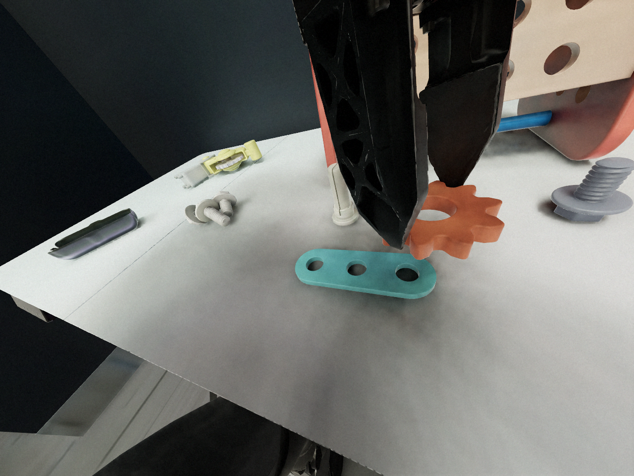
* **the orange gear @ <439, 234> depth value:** 78 millimetres
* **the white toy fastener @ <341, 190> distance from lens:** 173 millimetres
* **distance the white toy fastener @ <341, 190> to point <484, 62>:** 111 millimetres
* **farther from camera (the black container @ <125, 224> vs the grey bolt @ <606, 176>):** The black container
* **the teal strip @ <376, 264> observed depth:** 143 millimetres
